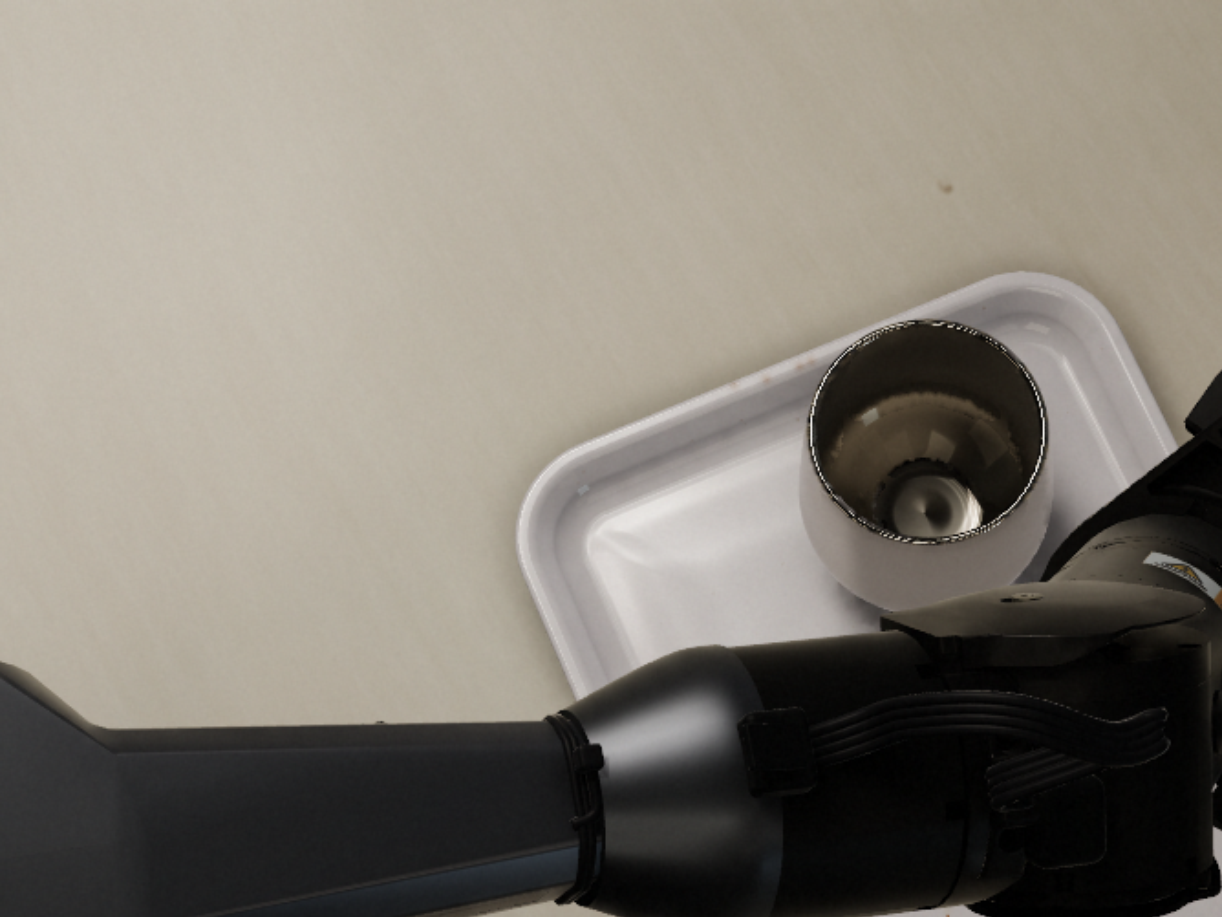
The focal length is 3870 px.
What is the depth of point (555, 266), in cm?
120.1
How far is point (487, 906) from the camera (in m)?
0.747
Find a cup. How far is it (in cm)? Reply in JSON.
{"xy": [893, 496], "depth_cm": 116.1}
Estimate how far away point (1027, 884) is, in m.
0.774
